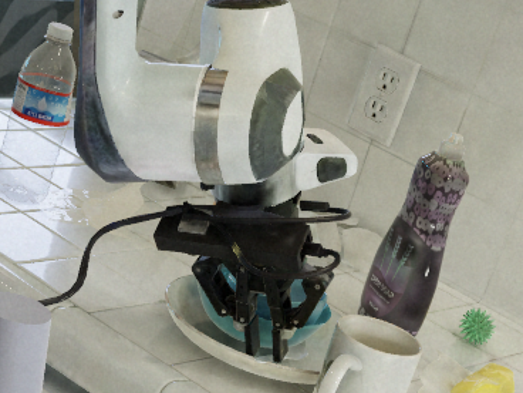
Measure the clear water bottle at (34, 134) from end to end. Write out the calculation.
Real size: about 18.7 cm
Endpoints: (18, 202), (58, 38)
Apparent size = sqrt((58 - 18)^2 + (202 - 38)^2) = 169 px
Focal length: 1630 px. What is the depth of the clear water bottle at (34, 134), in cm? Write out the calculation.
Depth = focal length * real size / apparent size = 1630 * 18.7 / 169 = 180.4 cm
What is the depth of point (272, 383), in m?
1.577
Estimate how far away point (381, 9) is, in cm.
203.4
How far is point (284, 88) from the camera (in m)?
1.312
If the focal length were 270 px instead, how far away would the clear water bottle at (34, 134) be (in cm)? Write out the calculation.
Depth = focal length * real size / apparent size = 270 * 18.7 / 169 = 29.9 cm
